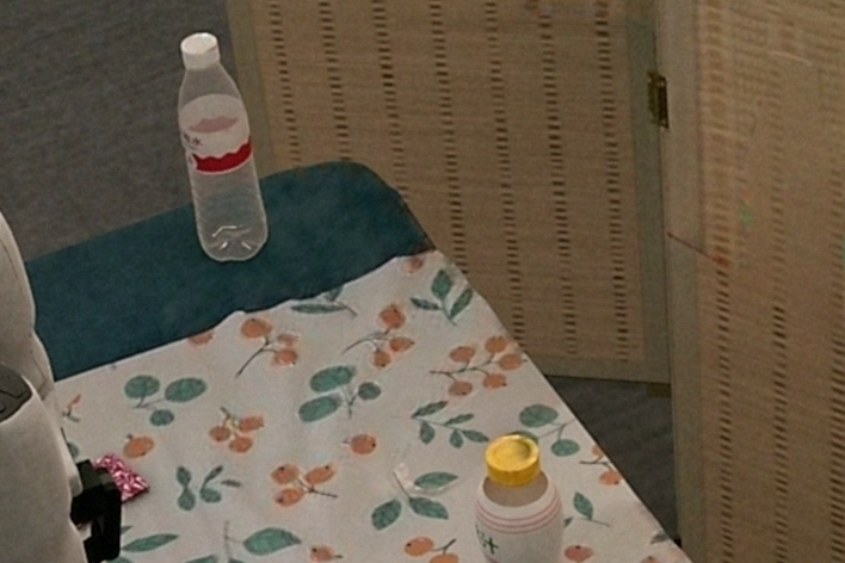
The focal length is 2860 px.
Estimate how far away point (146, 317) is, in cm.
254.5
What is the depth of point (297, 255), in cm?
258.1
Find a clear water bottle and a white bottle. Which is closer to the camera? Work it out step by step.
Clear water bottle: at (227, 138), depth ≈ 249.5 cm
White bottle: at (509, 549), depth ≈ 204.1 cm
Compare the depths: 204.1 < 249.5
Answer: white bottle
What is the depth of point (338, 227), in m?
2.605
